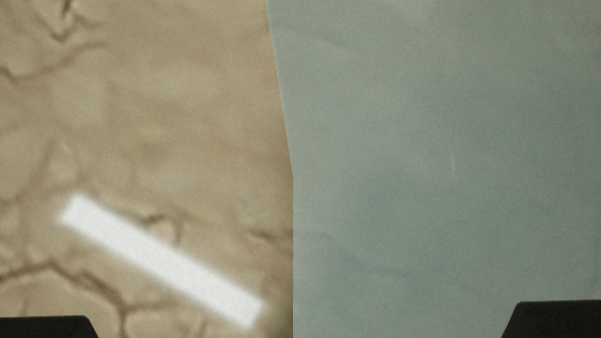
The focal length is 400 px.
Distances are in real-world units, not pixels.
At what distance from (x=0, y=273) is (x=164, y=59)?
11.4cm

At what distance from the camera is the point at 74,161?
0.168m

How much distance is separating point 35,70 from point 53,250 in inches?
3.00

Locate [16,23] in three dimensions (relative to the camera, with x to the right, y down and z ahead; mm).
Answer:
(-120, -61, 169)

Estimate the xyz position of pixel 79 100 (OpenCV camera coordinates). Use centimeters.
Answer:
(-9.3, -2.9, 16.9)

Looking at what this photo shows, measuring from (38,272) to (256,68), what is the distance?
126mm

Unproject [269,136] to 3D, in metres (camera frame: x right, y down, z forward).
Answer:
(-0.013, -0.014, 0.167)

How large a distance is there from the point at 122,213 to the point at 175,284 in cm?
3.7

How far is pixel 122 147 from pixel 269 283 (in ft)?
0.276

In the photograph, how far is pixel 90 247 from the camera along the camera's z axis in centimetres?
16.8

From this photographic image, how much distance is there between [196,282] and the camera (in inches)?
6.59

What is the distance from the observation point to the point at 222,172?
168mm

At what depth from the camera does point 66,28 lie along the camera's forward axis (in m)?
0.169

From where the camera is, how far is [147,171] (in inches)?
6.61

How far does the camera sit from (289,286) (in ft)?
0.547

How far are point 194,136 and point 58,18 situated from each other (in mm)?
77

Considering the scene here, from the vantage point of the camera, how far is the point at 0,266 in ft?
0.553

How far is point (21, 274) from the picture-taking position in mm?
168
